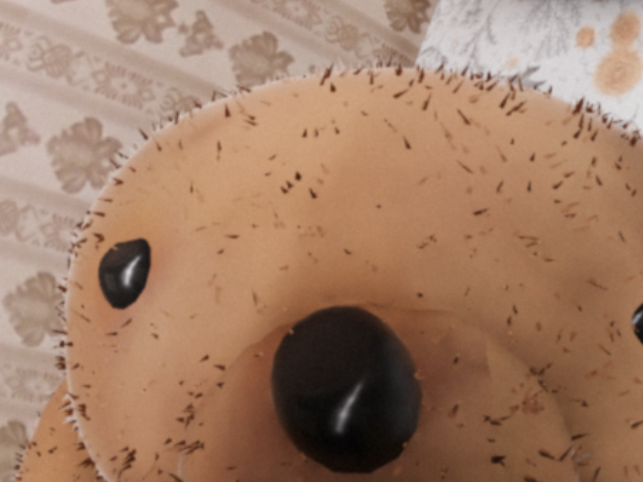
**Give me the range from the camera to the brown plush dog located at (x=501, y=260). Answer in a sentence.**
Measured from the camera, the brown plush dog located at (x=501, y=260) is 78 millimetres away.

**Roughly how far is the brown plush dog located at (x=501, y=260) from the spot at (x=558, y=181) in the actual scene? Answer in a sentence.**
The vector from the brown plush dog located at (x=501, y=260) to the spot at (x=558, y=181) has a length of 16 millimetres.

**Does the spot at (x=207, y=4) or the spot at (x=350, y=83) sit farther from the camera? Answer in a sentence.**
Between the spot at (x=350, y=83) and the spot at (x=207, y=4), the one that lies farther from the camera is the spot at (x=207, y=4).

